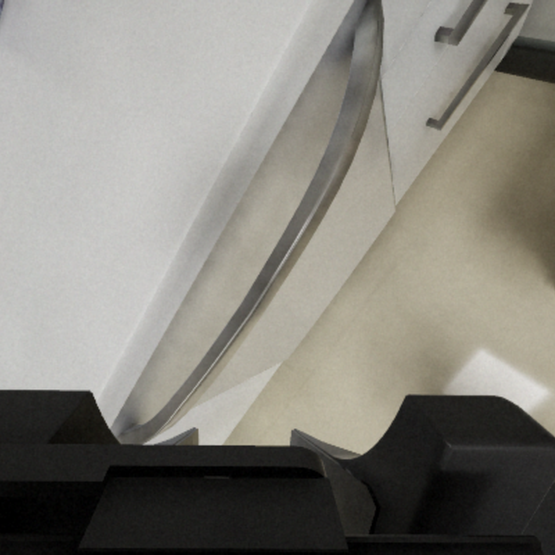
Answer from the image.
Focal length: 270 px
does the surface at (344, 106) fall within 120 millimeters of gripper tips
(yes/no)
No.
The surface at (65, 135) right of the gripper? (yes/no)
No.
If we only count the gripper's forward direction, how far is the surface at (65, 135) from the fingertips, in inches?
10 inches.
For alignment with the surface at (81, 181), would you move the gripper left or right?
Left.
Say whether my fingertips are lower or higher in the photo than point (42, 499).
Higher.
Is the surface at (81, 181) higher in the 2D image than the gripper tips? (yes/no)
Yes.
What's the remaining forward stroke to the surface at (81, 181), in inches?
8 inches.
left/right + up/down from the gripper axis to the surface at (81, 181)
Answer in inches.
Left by 7 inches, then up by 5 inches.
